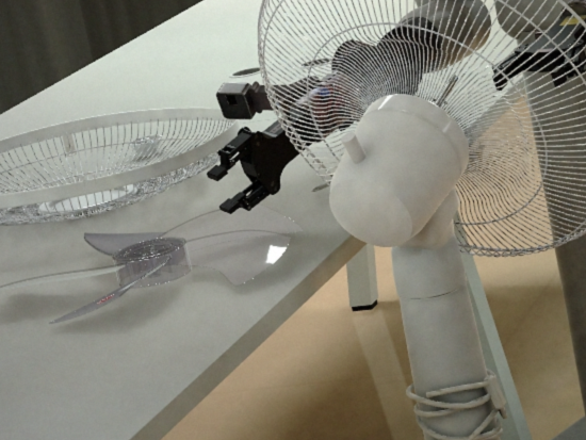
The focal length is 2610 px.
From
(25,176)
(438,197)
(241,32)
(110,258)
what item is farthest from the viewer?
(241,32)

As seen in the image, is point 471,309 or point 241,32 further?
point 241,32

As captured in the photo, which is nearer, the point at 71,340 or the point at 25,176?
the point at 71,340

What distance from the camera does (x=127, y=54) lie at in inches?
186.96

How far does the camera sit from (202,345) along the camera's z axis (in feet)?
8.966

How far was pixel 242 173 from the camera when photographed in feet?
11.606

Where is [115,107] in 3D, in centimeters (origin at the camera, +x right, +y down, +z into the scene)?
(-28.9, -18.4, 424.1)

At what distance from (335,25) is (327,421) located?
31.49 inches

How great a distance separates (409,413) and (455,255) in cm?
212.2

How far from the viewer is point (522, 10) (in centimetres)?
336.1

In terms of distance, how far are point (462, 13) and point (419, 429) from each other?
151.6 centimetres

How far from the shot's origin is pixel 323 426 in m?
4.909

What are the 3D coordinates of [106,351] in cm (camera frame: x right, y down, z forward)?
(-20.0, 14.0, 279.1)

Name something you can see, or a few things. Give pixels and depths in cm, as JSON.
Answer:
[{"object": "clear fan blade", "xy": [220, 248], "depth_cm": 302.8}, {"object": "white fan stand", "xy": [453, 379], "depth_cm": 279.3}]

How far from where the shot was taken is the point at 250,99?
3221 millimetres

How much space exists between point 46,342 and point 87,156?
1.031 meters

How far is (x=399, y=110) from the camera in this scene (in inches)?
106.57

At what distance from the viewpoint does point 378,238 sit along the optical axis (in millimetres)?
2696
